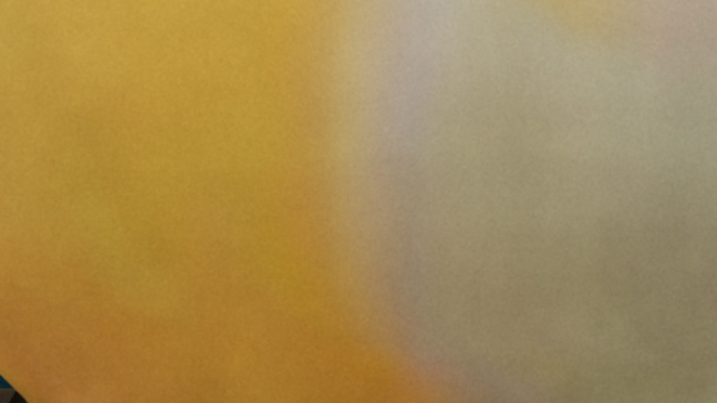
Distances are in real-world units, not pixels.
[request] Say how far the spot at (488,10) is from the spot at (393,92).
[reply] 0.3 in
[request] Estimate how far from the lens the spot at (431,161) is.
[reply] 3.6 in
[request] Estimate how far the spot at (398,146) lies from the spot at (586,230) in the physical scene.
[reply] 0.5 in
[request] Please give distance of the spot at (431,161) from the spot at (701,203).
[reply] 0.7 in
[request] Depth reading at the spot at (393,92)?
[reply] 3.5 in
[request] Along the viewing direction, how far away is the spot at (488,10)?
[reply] 3.3 in
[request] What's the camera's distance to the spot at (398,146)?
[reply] 3.5 in
